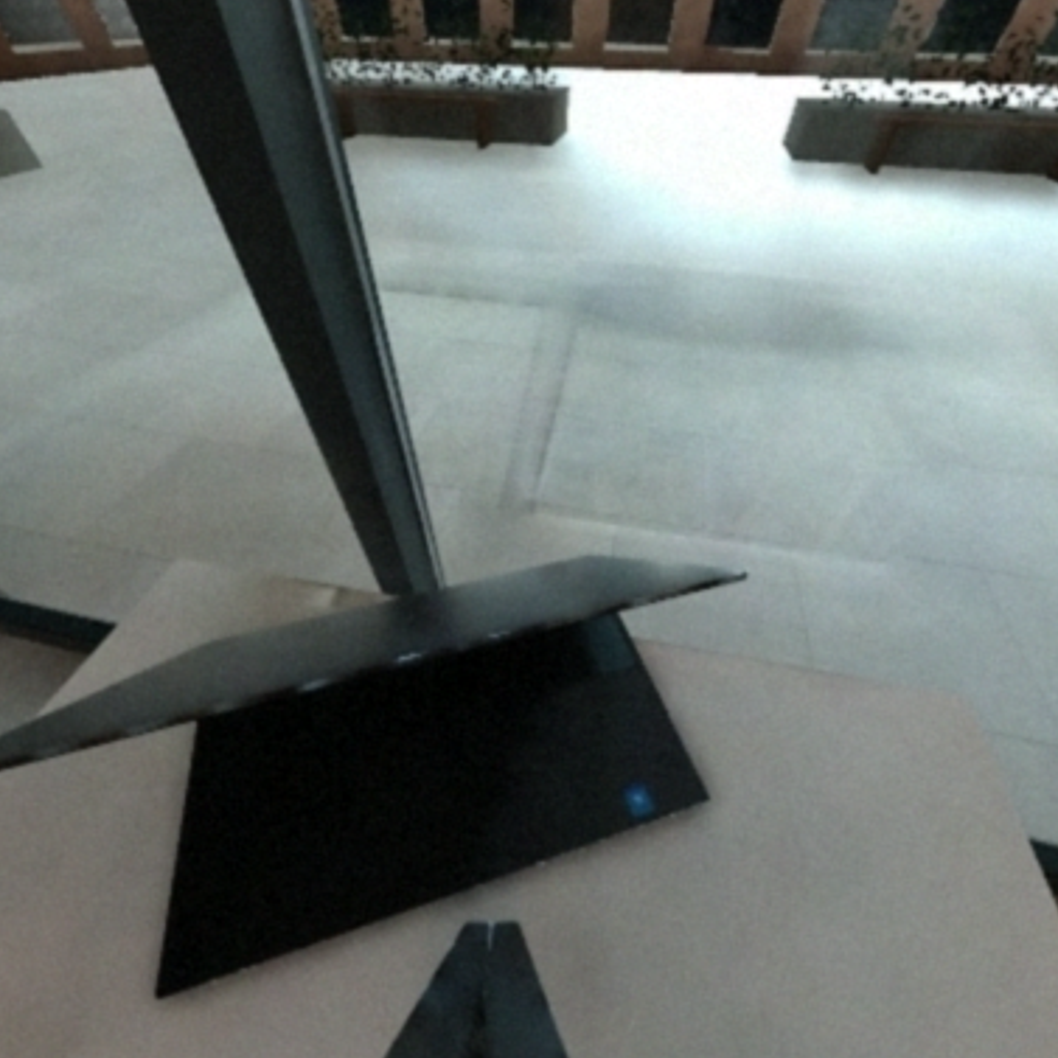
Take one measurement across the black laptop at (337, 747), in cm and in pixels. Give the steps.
Actual span ≈ 21.3 cm
Edges: (293, 623), (397, 914)
Span in the image = √((397 - 293)² + (914 - 623)²) = 309 px
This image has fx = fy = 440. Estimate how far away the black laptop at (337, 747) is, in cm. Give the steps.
Depth = focal length · actual span / span in the image = 440 · 21.3 / 309 = 30.3 cm
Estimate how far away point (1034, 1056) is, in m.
0.263
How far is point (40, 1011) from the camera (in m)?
0.270
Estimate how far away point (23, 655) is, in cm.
122.4
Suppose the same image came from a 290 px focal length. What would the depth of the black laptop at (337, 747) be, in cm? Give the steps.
Depth = focal length · actual span / span in the image = 290 · 21.3 / 309 = 20.0 cm
